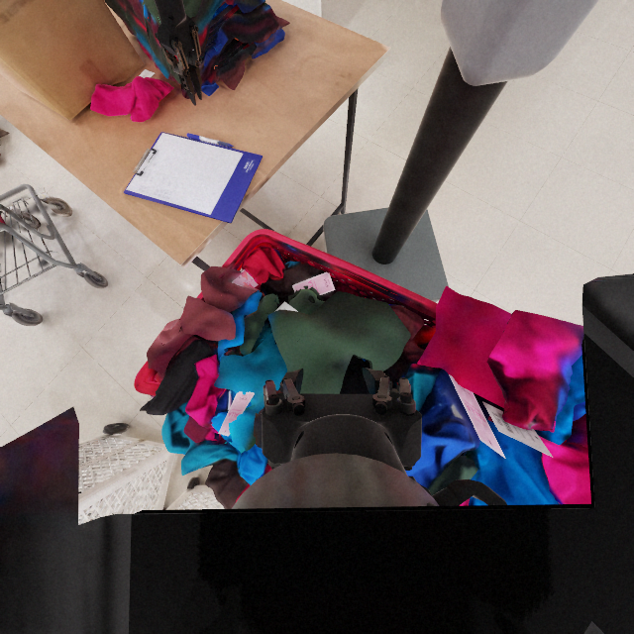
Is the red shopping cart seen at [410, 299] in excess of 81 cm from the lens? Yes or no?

No.

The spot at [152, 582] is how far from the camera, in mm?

14

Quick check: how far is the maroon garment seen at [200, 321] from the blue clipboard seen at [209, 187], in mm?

418

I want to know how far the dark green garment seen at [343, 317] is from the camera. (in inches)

13.6

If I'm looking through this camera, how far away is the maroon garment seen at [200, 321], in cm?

40.8

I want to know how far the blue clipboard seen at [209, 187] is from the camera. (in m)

0.580

